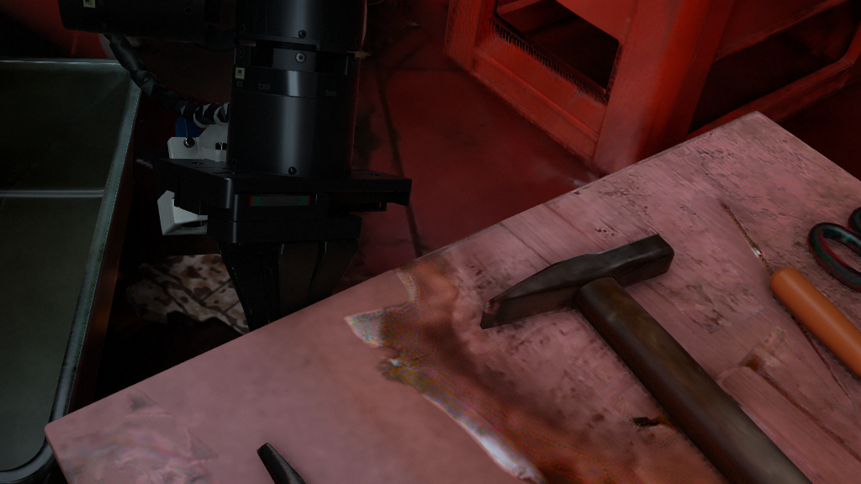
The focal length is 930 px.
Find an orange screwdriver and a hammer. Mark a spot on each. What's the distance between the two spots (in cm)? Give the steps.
Orange screwdriver: at (812, 299), depth ≈ 43.4 cm
Hammer: at (537, 297), depth ≈ 41.7 cm
Difference across the image ≈ 13.1 cm
Depth difference = 43.4 - 41.7 = 1.7 cm
Distance = sqrt(difference across the image^2 + depth difference^2) = sqrt(13.1^2 + 1.7^2) = 13.2 cm
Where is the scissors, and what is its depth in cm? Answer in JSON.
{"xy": [821, 256], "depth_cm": 47.0}
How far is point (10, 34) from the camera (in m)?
0.93
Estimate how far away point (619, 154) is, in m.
0.84
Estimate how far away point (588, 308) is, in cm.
41.9
